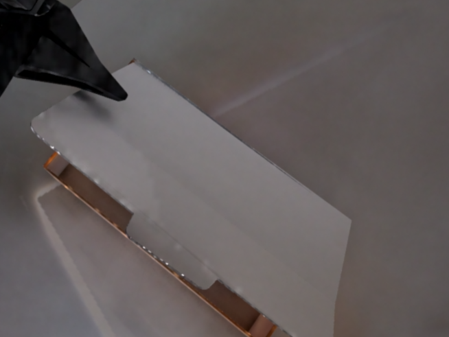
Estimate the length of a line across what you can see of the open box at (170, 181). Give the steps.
Real size: about 21.8 cm
Edges: (61, 100), (335, 304)
Size in pixels = sqrt((335 - 61)^2 + (304 - 100)^2) = 342 px
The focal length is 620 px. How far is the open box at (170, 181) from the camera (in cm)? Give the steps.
Depth = focal length * real size / size in pixels = 620 * 21.8 / 342 = 39.5 cm
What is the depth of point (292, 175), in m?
0.57
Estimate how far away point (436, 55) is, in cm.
59.9
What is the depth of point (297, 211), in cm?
45.9
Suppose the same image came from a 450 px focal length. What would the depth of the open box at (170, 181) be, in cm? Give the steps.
Depth = focal length * real size / size in pixels = 450 * 21.8 / 342 = 28.7 cm
